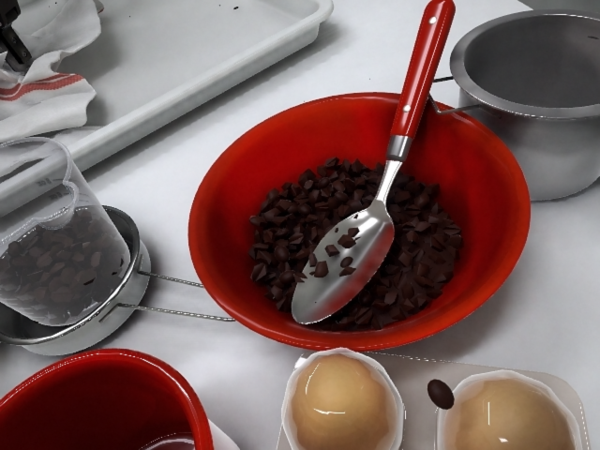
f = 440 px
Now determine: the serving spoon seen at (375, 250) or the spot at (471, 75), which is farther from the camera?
the spot at (471, 75)

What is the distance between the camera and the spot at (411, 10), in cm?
42.5 centimetres

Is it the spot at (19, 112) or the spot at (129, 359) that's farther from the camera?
the spot at (19, 112)

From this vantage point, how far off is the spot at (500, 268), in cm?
17.7 centimetres

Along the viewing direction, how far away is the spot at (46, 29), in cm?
52.0 centimetres

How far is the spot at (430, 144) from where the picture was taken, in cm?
25.4 centimetres

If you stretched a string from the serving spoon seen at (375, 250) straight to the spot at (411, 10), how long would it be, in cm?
30.3 centimetres

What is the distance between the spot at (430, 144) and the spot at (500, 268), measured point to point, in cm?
10.0 centimetres

